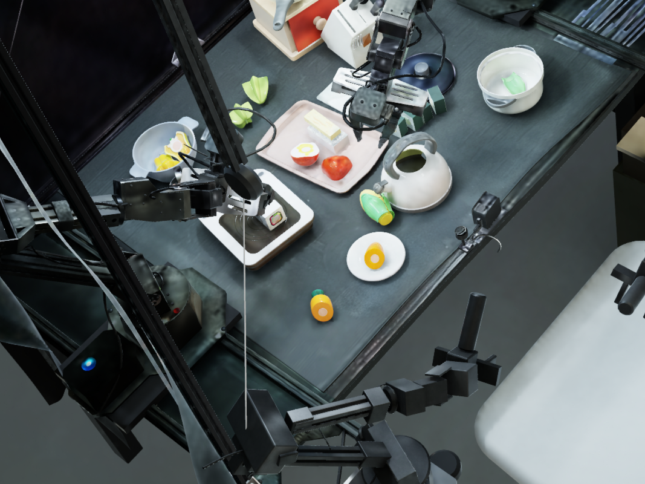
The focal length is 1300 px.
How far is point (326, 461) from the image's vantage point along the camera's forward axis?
5.726 ft

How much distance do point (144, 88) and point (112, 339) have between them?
0.624 meters

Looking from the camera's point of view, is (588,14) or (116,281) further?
(588,14)

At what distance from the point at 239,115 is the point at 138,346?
506 mm

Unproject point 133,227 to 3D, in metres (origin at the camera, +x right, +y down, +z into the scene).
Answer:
(-0.341, -0.027, 2.346)

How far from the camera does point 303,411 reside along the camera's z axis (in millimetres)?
1658

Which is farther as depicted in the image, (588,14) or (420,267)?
(588,14)

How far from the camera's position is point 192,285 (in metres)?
2.198

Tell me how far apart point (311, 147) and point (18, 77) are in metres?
1.115

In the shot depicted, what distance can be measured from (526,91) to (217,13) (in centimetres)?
68.2

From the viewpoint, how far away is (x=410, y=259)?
217.0cm

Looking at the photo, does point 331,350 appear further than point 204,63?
Yes

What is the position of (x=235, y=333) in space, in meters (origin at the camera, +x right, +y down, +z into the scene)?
(-0.145, 0.152, 2.160)

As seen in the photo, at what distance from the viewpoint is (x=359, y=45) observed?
2.379m

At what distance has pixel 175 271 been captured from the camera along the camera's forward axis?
2129mm

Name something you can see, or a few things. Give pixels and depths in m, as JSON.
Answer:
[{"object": "red tomato", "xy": [340, 164], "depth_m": 2.296}, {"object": "pale toy kettle", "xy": [422, 191], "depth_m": 2.190}, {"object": "white round container", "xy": [494, 97], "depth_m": 2.271}]

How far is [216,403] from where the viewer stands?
6.845 ft

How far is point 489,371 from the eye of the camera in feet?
5.993
